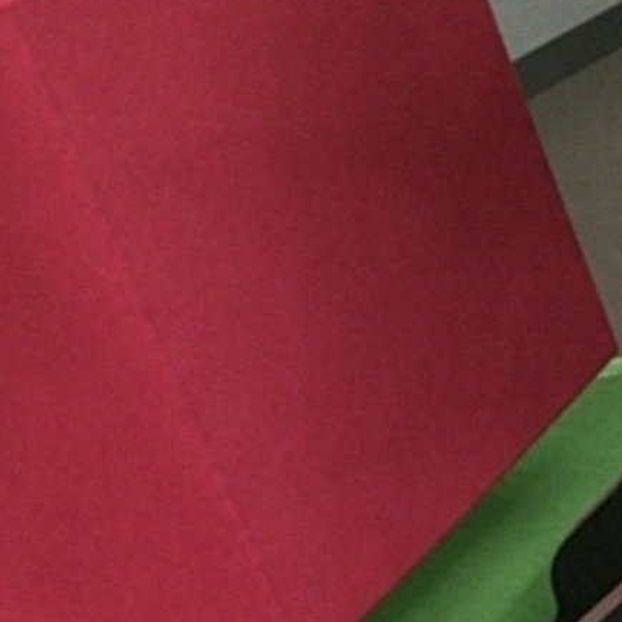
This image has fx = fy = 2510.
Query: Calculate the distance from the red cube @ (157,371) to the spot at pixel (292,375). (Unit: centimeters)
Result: 1.7 cm
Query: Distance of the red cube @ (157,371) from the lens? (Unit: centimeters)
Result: 23.3 cm
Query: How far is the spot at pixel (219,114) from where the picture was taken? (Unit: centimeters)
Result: 24.2 cm
